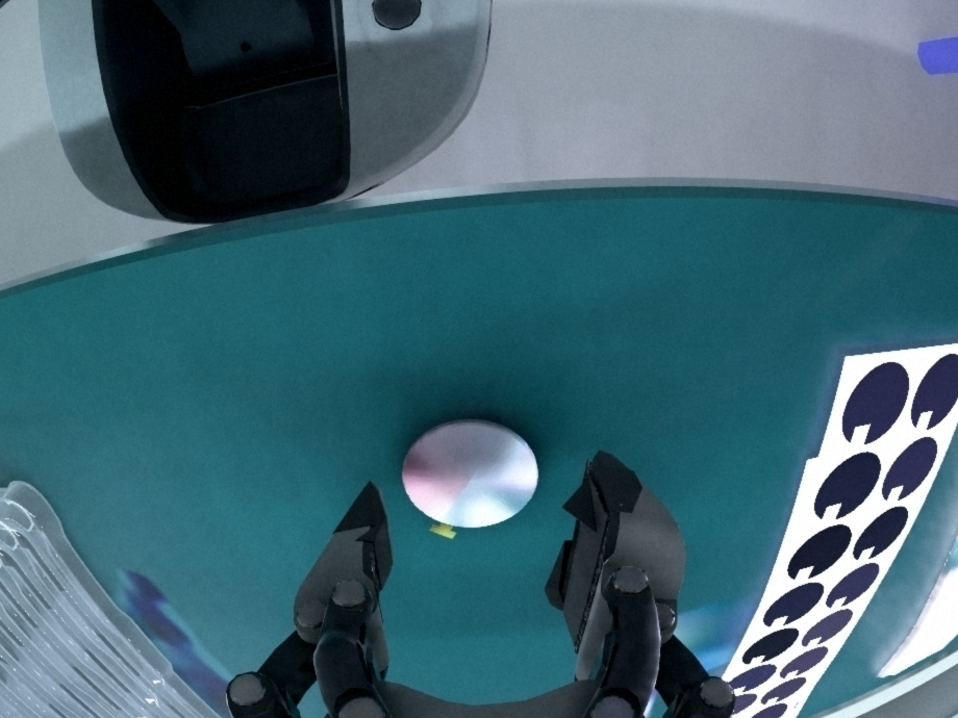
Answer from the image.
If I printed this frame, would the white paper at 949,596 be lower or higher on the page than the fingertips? lower
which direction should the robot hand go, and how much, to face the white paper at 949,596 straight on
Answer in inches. 14.1 right, then 5.9 down
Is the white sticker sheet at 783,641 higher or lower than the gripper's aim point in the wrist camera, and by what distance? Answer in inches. 5.4 down
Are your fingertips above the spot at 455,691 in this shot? yes
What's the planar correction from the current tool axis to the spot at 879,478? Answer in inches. 7.2 right, then 0.5 down
